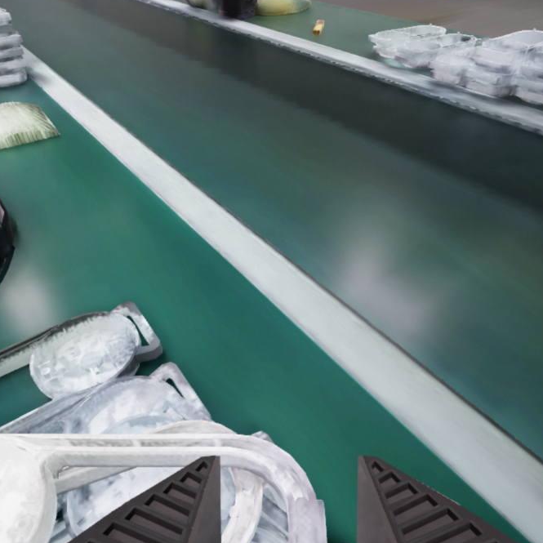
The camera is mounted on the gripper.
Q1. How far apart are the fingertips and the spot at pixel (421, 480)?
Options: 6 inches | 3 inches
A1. 6 inches

